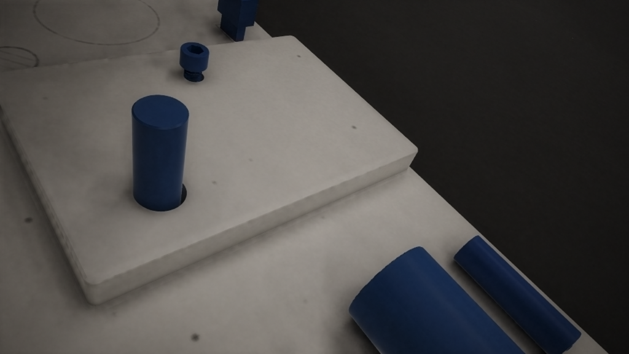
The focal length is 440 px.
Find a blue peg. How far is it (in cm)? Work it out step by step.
Position in the image: (162, 130)
Endpoints: (132, 153), (185, 153)
Span in the image = 185 - 132 = 53 px
Actual span ≈ 1.5 cm
Distance = focal length × actual span / span in the image = 440 × 1.5 / 53 = 12.5 cm
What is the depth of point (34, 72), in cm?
17.6
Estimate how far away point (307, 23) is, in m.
0.321
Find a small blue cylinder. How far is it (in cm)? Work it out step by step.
Position in the image: (195, 61)
Endpoints: (192, 81), (195, 42)
Span in the image = √((195 - 192)² + (81 - 42)²) = 39 px
Actual span ≈ 1.7 cm
Distance = focal length × actual span / span in the image = 440 × 1.7 / 39 = 19.2 cm
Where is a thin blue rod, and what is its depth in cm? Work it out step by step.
Position in the image: (492, 275)
Endpoints: (503, 310), (530, 283)
Span in the image = √((530 - 503)² + (310 - 283)²) = 38 px
Actual span ≈ 1.4 cm
Distance = focal length × actual span / span in the image = 440 × 1.4 / 38 = 16.2 cm
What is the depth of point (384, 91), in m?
0.282
